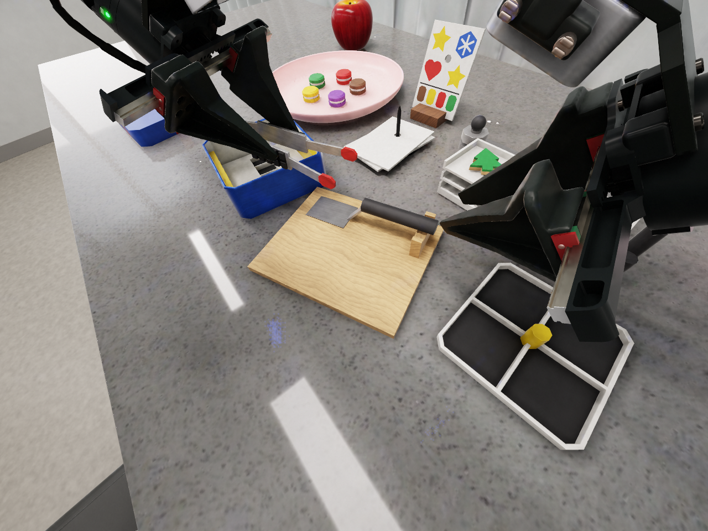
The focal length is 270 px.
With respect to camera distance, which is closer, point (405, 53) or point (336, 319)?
point (336, 319)

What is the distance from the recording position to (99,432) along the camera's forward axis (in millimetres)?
932

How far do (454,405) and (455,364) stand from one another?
0.030 m

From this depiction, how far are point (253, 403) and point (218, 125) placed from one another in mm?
229

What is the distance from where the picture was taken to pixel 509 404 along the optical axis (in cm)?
19.2

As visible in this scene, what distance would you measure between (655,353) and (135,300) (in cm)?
45.7

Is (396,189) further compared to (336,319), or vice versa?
(396,189)

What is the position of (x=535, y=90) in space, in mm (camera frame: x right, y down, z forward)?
(298, -286, 449)

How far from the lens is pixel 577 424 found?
18.7 cm

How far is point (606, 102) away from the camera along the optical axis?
0.134m

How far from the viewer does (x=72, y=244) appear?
144.5 centimetres

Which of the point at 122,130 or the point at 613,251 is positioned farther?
the point at 122,130

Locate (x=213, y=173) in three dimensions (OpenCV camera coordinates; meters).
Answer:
(-0.196, -0.128, 0.381)

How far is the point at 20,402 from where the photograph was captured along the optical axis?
1004 mm

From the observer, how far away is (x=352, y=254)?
275 mm

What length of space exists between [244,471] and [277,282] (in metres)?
0.148

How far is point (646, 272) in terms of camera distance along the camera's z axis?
0.251 m
